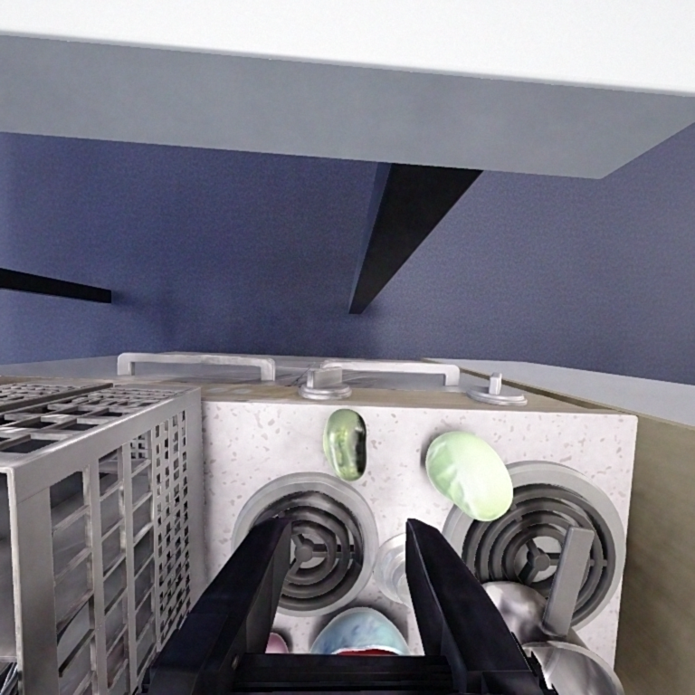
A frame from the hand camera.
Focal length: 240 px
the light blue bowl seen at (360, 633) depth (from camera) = 17.5 cm.
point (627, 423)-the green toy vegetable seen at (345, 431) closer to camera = The green toy vegetable seen at (345, 431).
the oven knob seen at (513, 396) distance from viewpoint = 24.3 cm.
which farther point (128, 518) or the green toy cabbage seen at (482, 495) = The green toy cabbage seen at (482, 495).
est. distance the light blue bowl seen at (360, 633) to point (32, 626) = 19.1 cm.
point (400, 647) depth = 17.2 cm.
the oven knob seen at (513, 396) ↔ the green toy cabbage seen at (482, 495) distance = 13.7 cm.
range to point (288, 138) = 6.3 cm.
